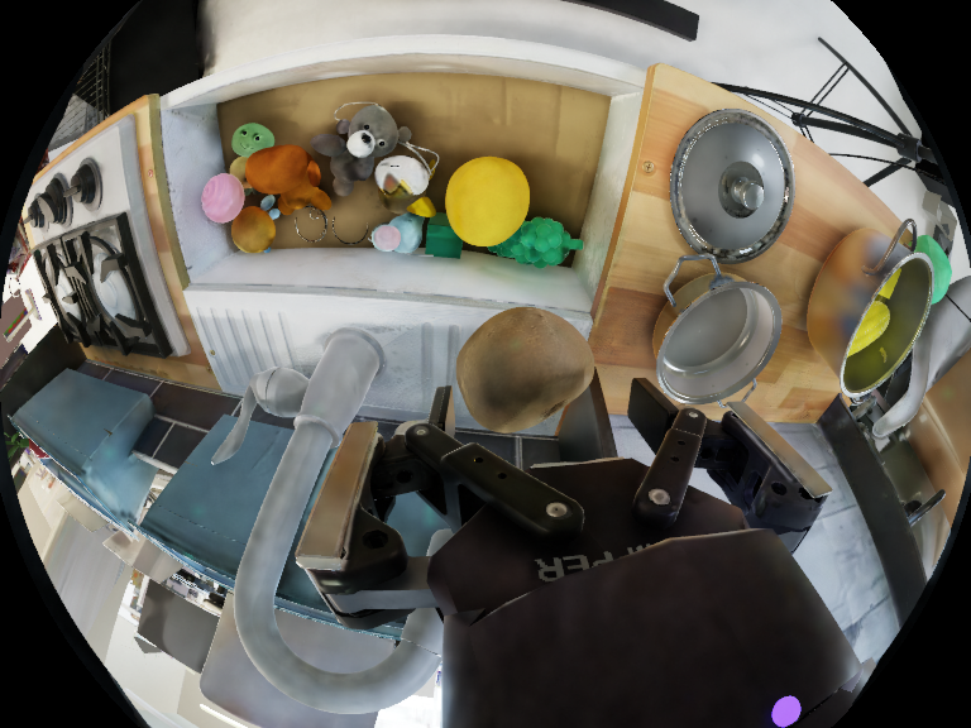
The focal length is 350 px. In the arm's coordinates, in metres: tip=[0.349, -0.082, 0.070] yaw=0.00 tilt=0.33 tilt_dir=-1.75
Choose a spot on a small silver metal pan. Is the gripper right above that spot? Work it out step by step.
Small silver metal pan: pixel (721, 346)
Going straight down, the gripper lands at: (533, 322)
Offset right in the image ≈ 0.148 m
Offset up in the image ≈ -0.018 m
Image right, in the arm's axes = (cos(yaw), sin(yaw)) = (cos(0.00), sin(0.00)) = (1.000, 0.000)
Image up, in the arm's axes = (-sin(yaw), cos(yaw)) = (0.000, 1.000)
Move = offset right × image right + offset up × image up = 0.148 × (1.000, 0.000) + (-0.018) × (0.000, 1.000) = (0.148, -0.018) m
Goal = tip + move = (0.349, -0.082) + (0.148, -0.018) = (0.497, -0.100) m
Length of the move = √(0.148² + (-0.018)²) = 0.149 m
Lined up (within 0.02 m)? 0.149 ≥ 0.02, so no
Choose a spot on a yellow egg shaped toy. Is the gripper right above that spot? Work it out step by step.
Yellow egg shaped toy: pixel (477, 197)
Going straight down, the gripper lands at: (533, 322)
Offset right in the image ≈ -0.035 m
Offset up in the image ≈ 0.070 m
Image right, in the arm's axes = (cos(yaw), sin(yaw)) = (cos(0.00), sin(0.00)) = (1.000, 0.000)
Image up, in the arm's axes = (-sin(yaw), cos(yaw)) = (0.000, 1.000)
Move = offset right × image right + offset up × image up = -0.035 × (1.000, 0.000) + 0.070 × (0.000, 1.000) = (-0.035, 0.070) m
Goal = tip + move = (0.349, -0.082) + (-0.035, 0.070) = (0.314, -0.012) m
Length of the move = √((-0.035)² + 0.070²) = 0.078 m
Lined up (within 0.02 m)? 0.078 ≥ 0.02, so no
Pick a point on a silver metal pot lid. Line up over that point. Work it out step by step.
Silver metal pot lid: pixel (752, 176)
Going straight down, the gripper lands at: (533, 322)
Offset right in the image ≈ 0.128 m
Offset up in the image ≈ 0.110 m
Image right, in the arm's axes = (cos(yaw), sin(yaw)) = (cos(0.00), sin(0.00)) = (1.000, 0.000)
Image up, in the arm's axes = (-sin(yaw), cos(yaw)) = (0.000, 1.000)
Move = offset right × image right + offset up × image up = 0.128 × (1.000, 0.000) + 0.110 × (0.000, 1.000) = (0.128, 0.110) m
Goal = tip + move = (0.349, -0.082) + (0.128, 0.110) = (0.477, 0.028) m
Length of the move = √(0.128² + 0.110²) = 0.169 m
Lined up to begin with (within 0.02 m)? 0.169 ≥ 0.02, so no
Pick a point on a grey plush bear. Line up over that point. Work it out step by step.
Grey plush bear: pixel (382, 138)
Going straight down, the gripper lands at: (533, 322)
Offset right in the image ≈ -0.101 m
Offset up in the image ≈ 0.115 m
Image right, in the arm's axes = (cos(yaw), sin(yaw)) = (cos(0.00), sin(0.00)) = (1.000, 0.000)
Image up, in the arm's axes = (-sin(yaw), cos(yaw)) = (0.000, 1.000)
Move = offset right × image right + offset up × image up = -0.101 × (1.000, 0.000) + 0.115 × (0.000, 1.000) = (-0.101, 0.115) m
Goal = tip + move = (0.349, -0.082) + (-0.101, 0.115) = (0.248, 0.033) m
Length of the move = √((-0.101)² + 0.115²) = 0.153 m
Lined up to begin with (within 0.02 m)? 0.153 ≥ 0.02, so no
